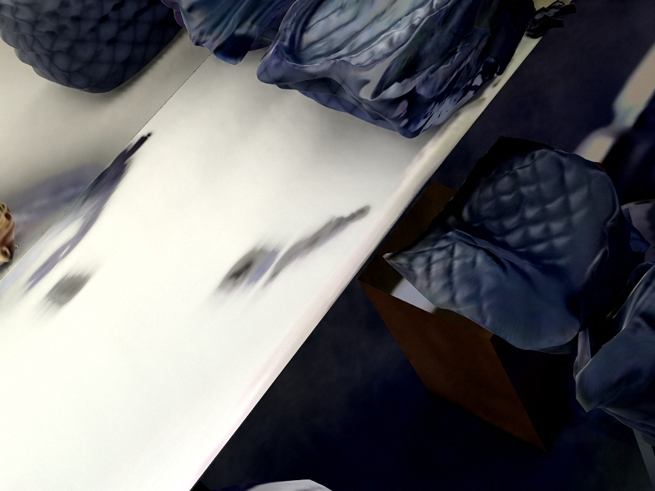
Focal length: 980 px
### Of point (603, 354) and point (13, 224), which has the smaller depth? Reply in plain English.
Pretty sure it's point (603, 354).

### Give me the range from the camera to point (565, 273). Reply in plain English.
Looks like 1.63 meters.

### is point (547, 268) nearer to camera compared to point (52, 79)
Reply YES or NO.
YES.

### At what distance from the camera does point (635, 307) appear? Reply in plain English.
About 1.55 meters from the camera.

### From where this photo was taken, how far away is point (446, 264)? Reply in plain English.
Roughly 1.67 meters.

